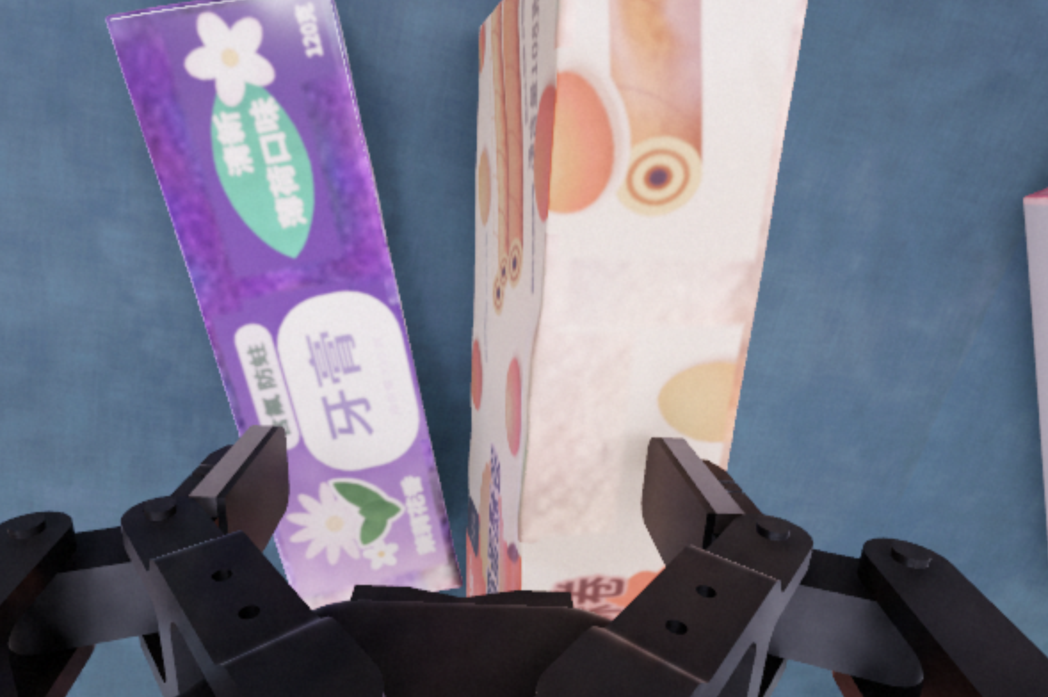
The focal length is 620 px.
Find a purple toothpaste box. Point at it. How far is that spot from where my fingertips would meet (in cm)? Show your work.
Where the fingertips would meet: pixel (465, 457), depth ≈ 15.5 cm
Purple toothpaste box: pixel (248, 153), depth ≈ 16.6 cm
Forward = object depth - fingertip depth = 16.6 - 15.5 = 1.1 cm
Right of the fingertips ≈ -5.8 cm
Down from the fingertips ≈ -7.9 cm
Total distance = √(forward² + right² + down²) = √(1.1² + (-5.8)² + (-7.9)²) = 9.9 cm
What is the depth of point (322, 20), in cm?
15.9
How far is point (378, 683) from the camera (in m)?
0.06
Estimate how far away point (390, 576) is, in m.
0.21
